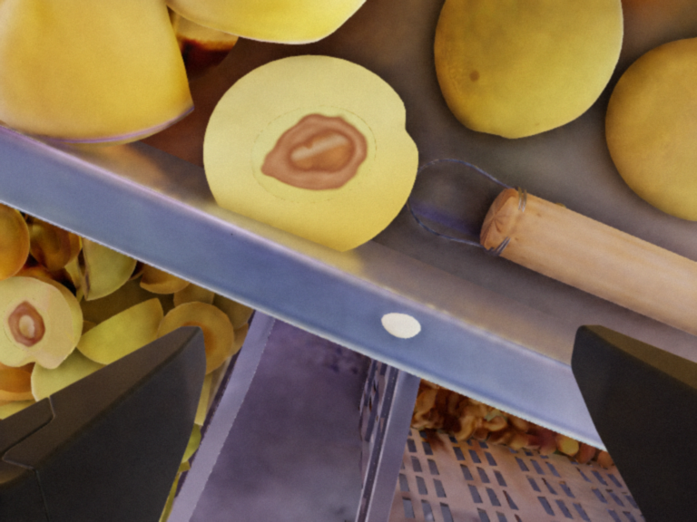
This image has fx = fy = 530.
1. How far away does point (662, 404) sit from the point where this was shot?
82mm.
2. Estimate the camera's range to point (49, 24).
119mm.
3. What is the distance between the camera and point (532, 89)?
161mm.
